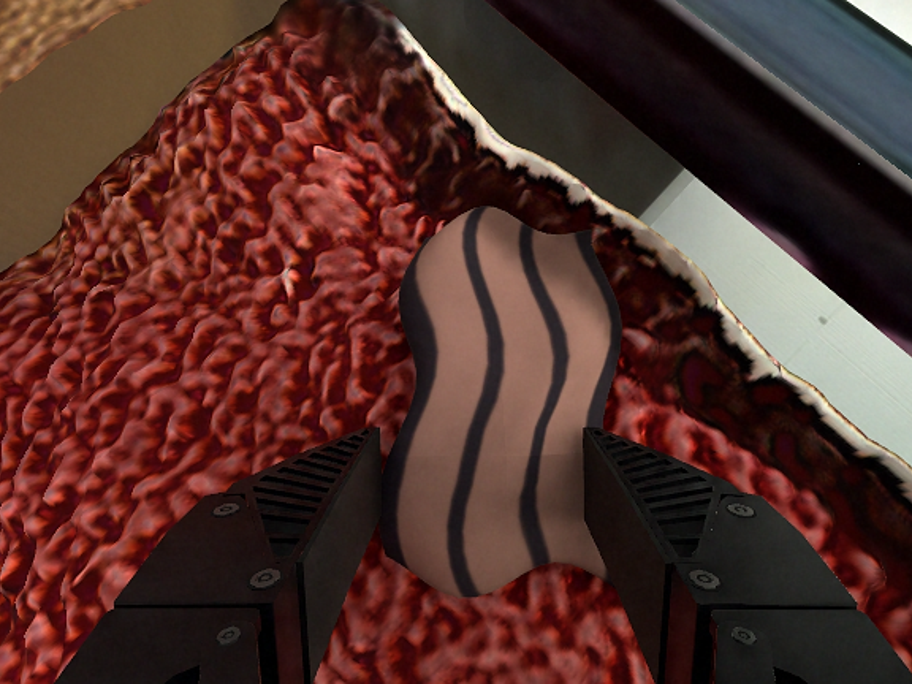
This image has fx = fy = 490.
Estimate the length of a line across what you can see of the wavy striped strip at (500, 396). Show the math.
Actual span ≈ 12.4 cm
Edge pixels: (496, 588), (505, 212)
Span in pixels = √((505 - 496)² + (588 - 212)²) = 376 px
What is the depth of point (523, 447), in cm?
13.8
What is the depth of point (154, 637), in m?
0.066
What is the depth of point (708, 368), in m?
0.177
